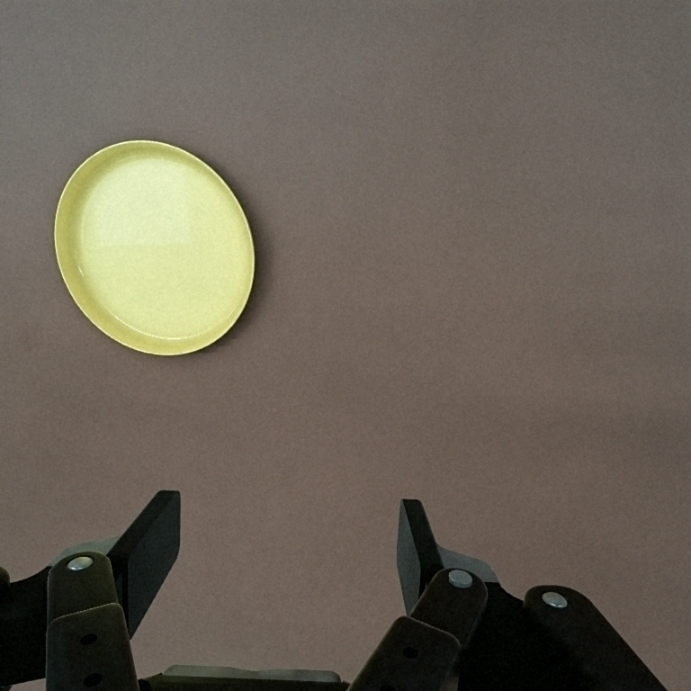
Distance, the yellow plate near (190, 252) to pixel (626, 661)? Answer: Close to 423mm.
Distance, pixel (385, 628) to pixel (605, 641)? Answer: Close to 508mm.
Distance, pixel (297, 154) to pixel (177, 345)? Answer: Close to 205mm.
Distance, pixel (330, 618) to pixel (355, 331)? Answer: Close to 327mm.
